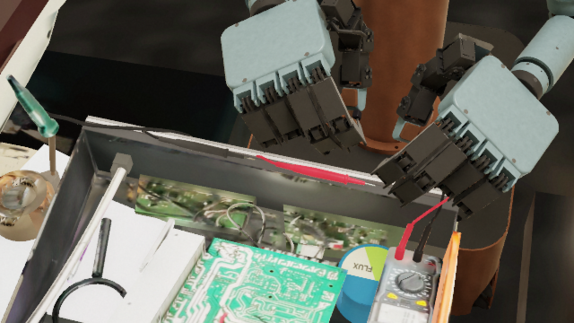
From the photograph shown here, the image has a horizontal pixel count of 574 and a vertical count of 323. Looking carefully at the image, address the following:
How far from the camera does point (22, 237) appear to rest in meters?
1.082

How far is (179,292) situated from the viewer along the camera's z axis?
939mm

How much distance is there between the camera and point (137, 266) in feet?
3.442

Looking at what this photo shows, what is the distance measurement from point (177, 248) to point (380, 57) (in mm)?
574

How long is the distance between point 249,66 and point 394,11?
1.626ft

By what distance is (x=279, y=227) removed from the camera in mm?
1093

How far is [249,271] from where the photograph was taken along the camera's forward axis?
979 millimetres

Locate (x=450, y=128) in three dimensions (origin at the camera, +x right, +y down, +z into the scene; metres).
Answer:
(0.158, -0.032, 0.856)

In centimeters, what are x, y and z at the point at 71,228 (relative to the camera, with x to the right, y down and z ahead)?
(-25.9, 8.0, 106.7)

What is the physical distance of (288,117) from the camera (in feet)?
2.866

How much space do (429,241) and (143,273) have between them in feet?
1.163

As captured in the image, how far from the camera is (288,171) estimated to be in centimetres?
104.3

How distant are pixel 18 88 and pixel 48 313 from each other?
10.16 inches

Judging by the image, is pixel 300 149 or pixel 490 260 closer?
pixel 490 260

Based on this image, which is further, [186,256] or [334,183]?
[334,183]

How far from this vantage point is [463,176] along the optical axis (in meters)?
0.868

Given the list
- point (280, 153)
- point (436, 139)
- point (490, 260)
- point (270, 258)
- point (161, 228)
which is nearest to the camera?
point (436, 139)
